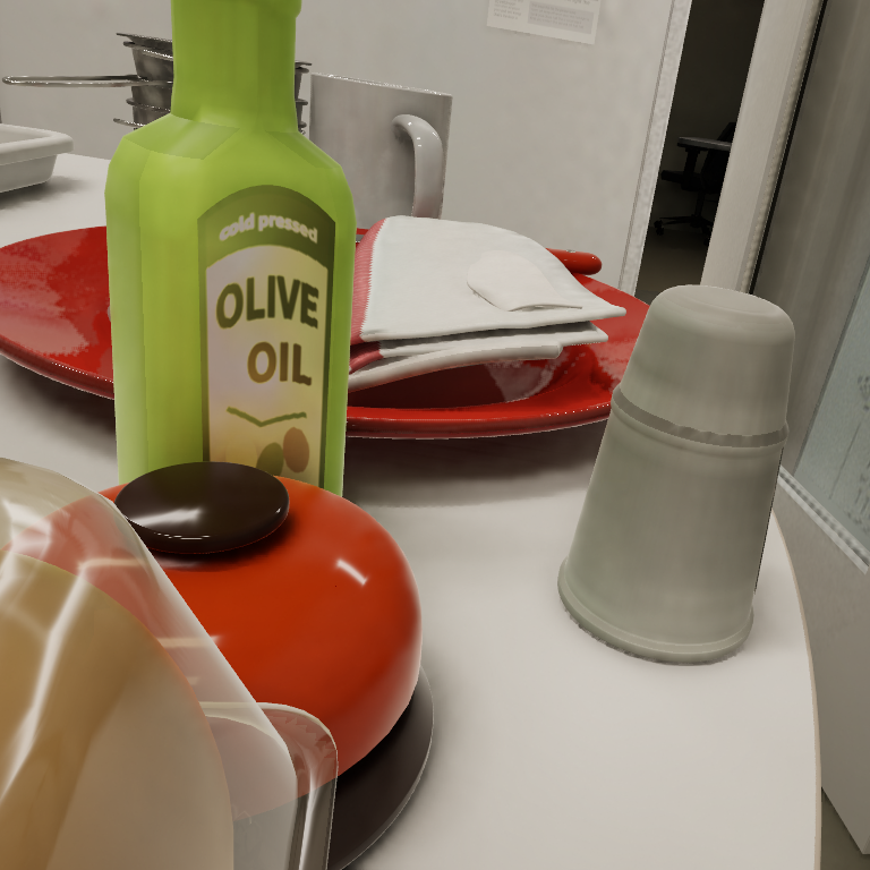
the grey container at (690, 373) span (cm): 7.6
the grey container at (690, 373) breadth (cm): 3.7
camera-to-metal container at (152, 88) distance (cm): 41.2
